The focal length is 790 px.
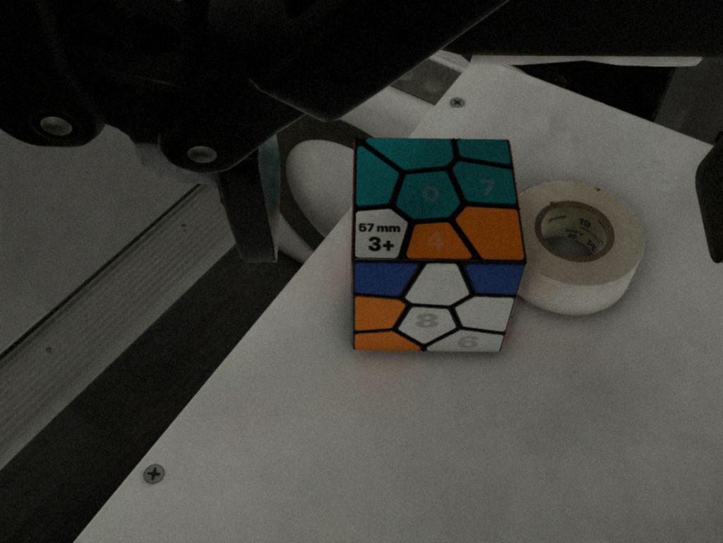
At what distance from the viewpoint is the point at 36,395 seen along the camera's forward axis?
46.18 inches

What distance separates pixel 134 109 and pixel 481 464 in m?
0.201

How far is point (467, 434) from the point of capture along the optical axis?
11.09 inches

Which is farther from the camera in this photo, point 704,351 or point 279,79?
point 704,351

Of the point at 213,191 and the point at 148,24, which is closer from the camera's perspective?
the point at 148,24

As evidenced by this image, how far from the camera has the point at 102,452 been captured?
1.130 metres

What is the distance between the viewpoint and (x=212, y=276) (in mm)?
1318

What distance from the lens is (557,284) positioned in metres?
0.298

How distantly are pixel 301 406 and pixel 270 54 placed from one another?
0.212 meters

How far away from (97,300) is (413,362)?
107.4cm

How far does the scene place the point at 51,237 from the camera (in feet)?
3.817

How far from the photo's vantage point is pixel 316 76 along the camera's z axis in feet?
0.288

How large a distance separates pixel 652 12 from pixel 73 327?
4.133 feet

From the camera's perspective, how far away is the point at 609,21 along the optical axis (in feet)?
0.296

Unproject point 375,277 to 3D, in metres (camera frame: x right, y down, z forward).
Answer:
(0.005, 0.002, 0.262)

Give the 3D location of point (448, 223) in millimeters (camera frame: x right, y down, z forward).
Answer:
(29, -16, 264)

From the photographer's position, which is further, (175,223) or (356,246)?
(175,223)
